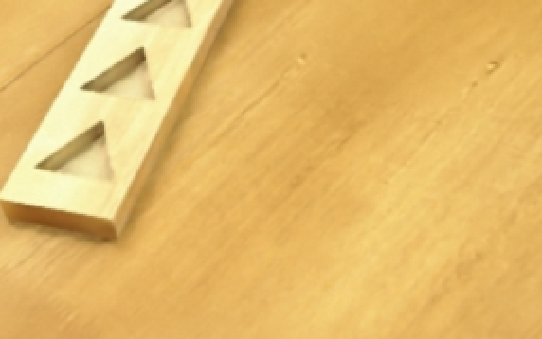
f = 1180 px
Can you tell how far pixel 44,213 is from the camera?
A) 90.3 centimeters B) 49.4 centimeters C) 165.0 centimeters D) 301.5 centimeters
B) 49.4 centimeters

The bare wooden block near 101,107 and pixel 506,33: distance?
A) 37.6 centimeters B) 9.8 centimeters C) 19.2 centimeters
C) 19.2 centimeters

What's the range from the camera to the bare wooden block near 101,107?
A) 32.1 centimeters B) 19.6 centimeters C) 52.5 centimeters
C) 52.5 centimeters

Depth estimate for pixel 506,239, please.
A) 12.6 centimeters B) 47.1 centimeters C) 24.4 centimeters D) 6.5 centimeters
B) 47.1 centimeters

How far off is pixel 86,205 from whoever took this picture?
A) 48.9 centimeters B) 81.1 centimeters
A) 48.9 centimeters

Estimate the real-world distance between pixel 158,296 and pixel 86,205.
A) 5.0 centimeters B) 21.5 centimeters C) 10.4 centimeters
A) 5.0 centimeters

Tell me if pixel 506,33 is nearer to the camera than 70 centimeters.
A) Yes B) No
A) Yes

